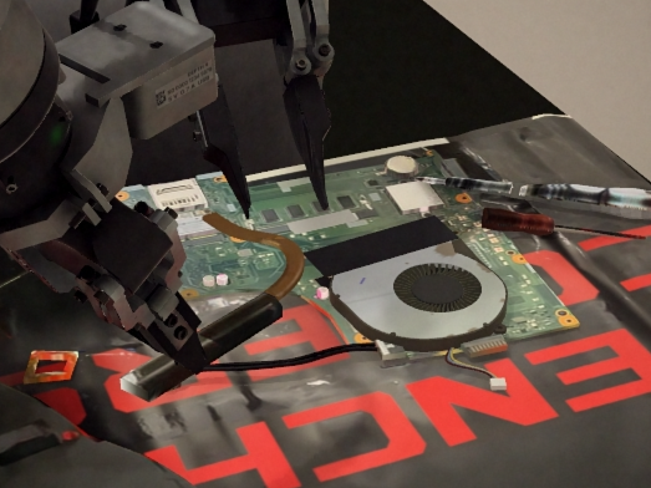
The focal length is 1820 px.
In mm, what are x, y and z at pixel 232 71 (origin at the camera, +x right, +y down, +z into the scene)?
(-58, -107, 1131)

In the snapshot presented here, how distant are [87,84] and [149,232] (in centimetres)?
5.7

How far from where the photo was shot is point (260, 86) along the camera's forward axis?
115.7 centimetres

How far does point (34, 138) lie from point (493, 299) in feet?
1.186

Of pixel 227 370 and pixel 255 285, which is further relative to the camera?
pixel 255 285

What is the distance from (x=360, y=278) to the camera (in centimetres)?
93.2

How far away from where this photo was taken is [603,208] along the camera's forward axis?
3.281ft

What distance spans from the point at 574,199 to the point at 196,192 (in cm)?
20.9

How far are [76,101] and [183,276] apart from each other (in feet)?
1.023

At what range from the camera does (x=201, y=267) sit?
954mm

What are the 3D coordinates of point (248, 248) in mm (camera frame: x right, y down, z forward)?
(-41, 2, 970)

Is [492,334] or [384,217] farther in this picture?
[384,217]

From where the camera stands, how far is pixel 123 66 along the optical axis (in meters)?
0.652

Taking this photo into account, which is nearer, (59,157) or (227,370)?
(59,157)

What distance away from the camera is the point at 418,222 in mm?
977

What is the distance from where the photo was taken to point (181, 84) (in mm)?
663

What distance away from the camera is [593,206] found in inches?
39.41
